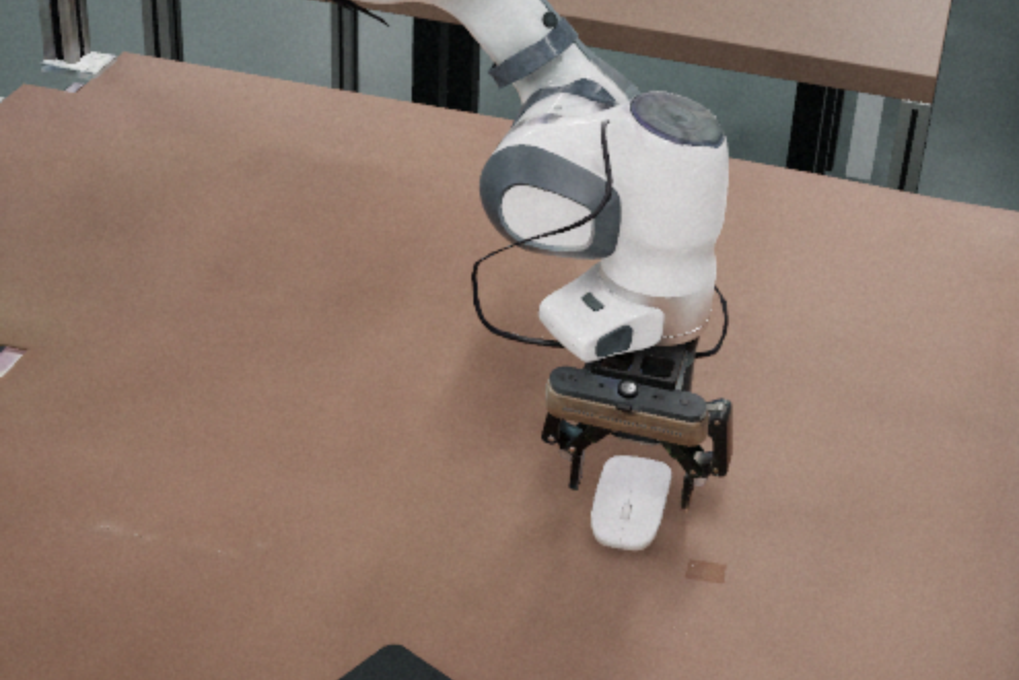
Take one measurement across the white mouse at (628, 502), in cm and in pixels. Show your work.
Physical size ≈ 5.7 cm
Edges: (595, 494), (662, 511)
Size in pixels = √((662 − 595)² + (511 − 494)²) = 69 px
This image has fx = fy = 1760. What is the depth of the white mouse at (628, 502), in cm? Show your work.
Depth = focal length × physical size ÷ size in pixels = 1760 × 5.7 ÷ 69 = 145.4 cm
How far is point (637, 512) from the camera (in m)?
1.426
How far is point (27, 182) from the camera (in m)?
1.831
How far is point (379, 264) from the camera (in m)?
1.752
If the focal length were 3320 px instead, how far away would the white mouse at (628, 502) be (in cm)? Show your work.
Depth = focal length × physical size ÷ size in pixels = 3320 × 5.7 ÷ 69 = 274.3 cm
